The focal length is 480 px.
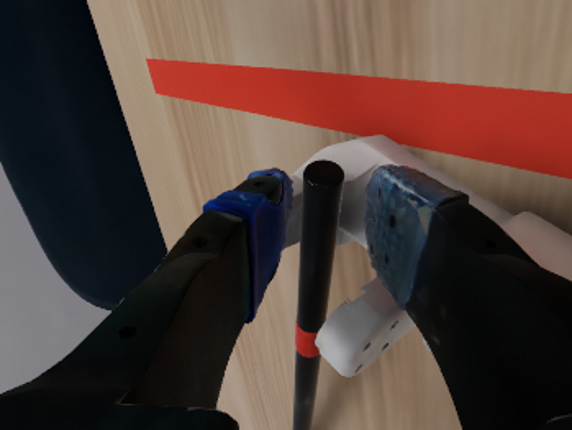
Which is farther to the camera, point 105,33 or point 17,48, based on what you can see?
point 17,48

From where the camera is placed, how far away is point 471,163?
0.136 meters

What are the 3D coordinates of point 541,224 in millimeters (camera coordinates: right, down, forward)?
(64, 2, 124)

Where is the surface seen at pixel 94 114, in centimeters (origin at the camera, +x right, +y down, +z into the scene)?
(-16.1, -8.4, 39.1)

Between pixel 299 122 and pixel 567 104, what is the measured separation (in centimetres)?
9.5

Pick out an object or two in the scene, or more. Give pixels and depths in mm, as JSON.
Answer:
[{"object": "black rod", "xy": [312, 238], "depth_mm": 144}]

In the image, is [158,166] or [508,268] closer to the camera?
[508,268]

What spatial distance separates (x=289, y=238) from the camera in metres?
0.154

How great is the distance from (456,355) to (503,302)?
0.85 inches

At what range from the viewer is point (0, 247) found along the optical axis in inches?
32.74

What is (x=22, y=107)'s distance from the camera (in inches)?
14.73

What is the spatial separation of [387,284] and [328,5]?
9.1 cm

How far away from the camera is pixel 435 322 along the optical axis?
96mm

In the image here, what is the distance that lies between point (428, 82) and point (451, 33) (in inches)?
0.57

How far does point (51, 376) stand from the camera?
0.164ft

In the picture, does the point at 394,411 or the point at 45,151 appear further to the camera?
the point at 45,151

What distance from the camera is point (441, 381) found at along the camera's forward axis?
0.185 metres

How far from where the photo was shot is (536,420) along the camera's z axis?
66 millimetres
